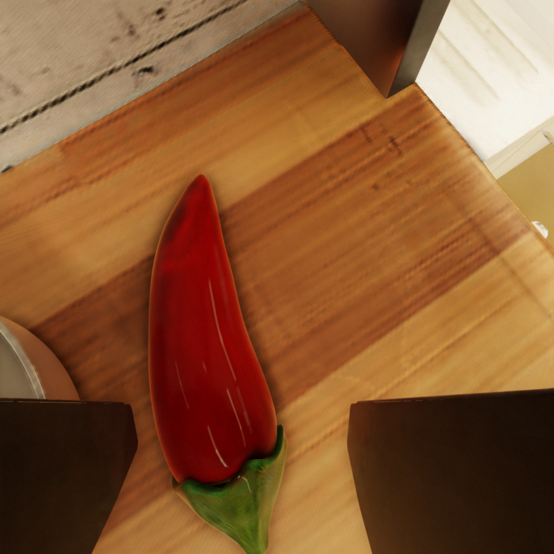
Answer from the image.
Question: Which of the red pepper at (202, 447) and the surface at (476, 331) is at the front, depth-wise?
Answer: red pepper at (202, 447)

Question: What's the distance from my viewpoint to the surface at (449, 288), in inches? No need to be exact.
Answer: 5

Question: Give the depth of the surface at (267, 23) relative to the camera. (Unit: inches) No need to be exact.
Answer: 5

